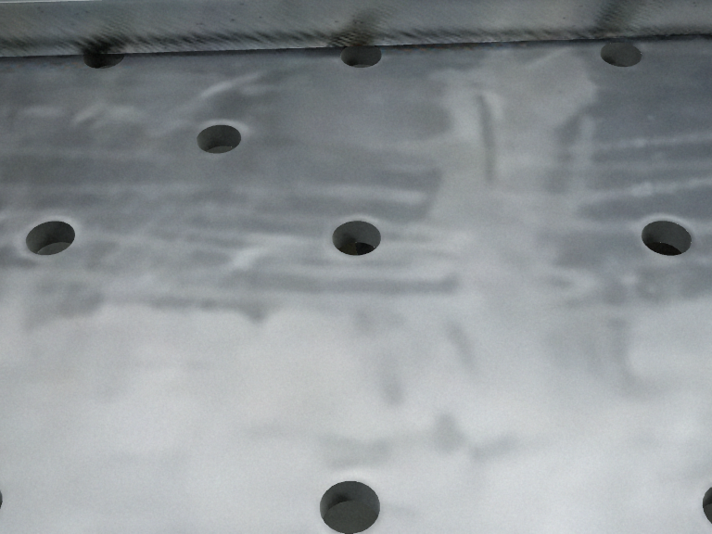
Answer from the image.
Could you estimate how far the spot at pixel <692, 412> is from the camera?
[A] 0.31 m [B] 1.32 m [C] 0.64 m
[A] 0.31 m
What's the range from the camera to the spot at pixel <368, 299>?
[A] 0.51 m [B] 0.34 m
[B] 0.34 m
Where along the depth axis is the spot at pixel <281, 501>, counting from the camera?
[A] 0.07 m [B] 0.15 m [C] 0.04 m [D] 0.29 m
[D] 0.29 m
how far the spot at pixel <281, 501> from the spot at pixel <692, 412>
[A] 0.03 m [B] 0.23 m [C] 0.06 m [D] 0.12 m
[D] 0.12 m
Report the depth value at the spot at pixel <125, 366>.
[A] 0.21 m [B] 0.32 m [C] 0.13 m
[B] 0.32 m
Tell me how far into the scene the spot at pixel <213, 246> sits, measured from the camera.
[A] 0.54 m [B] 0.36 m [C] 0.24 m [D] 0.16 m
[B] 0.36 m
